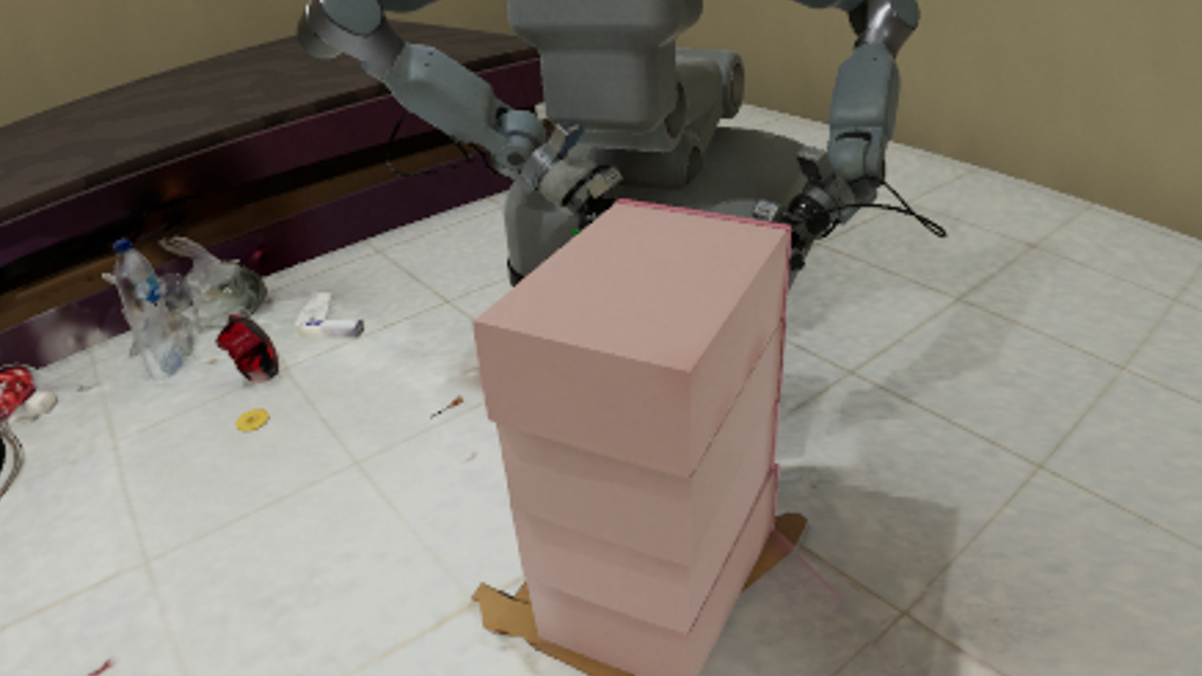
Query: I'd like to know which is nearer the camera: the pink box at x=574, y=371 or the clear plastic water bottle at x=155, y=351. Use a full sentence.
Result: Of the clear plastic water bottle at x=155, y=351 and the pink box at x=574, y=371, the one nearer the lens is the pink box.
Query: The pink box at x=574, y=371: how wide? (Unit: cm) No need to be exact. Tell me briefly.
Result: For the pink box at x=574, y=371, the width is 25 centimetres.
